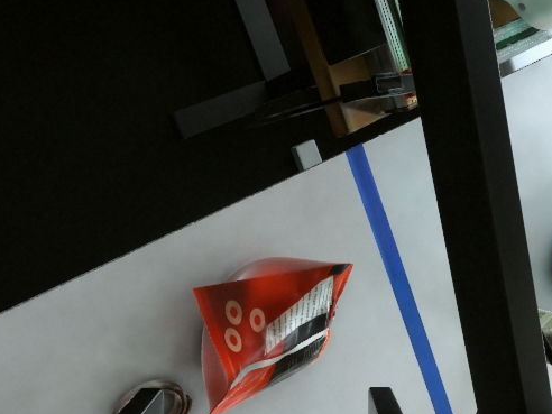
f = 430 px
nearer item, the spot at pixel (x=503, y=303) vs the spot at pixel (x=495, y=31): the spot at pixel (x=503, y=303)
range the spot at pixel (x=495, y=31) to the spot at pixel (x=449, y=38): 40 cm
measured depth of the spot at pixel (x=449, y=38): 14 cm
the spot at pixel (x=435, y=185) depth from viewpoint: 16 cm
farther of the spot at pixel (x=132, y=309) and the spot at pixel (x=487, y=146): the spot at pixel (x=132, y=309)
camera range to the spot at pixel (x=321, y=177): 42 cm
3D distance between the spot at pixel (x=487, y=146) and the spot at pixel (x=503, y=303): 6 cm
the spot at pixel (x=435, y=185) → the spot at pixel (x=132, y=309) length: 27 cm
